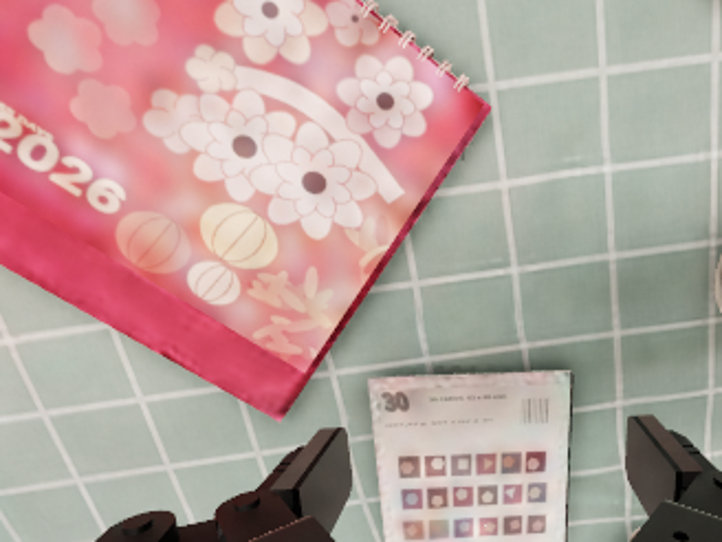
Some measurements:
Which is nearer in depth, point [362, 333] or point [14, 439]? Reply in plain English.
Answer: It looks like point [362, 333] is nearer.
Please compare point [359, 34] and point [64, 342] and say which is nearer to the camera. Reply in plain English.
Answer: The nearer one is point [359, 34].
In terms of depth, which comes first from the camera: point [16, 432] or point [586, 250]? Reply in plain English.
Answer: Point [586, 250].
Find the depth of point [428, 199]. Reply in plain English.
Answer: Roughly 21.0cm from the viewpoint.
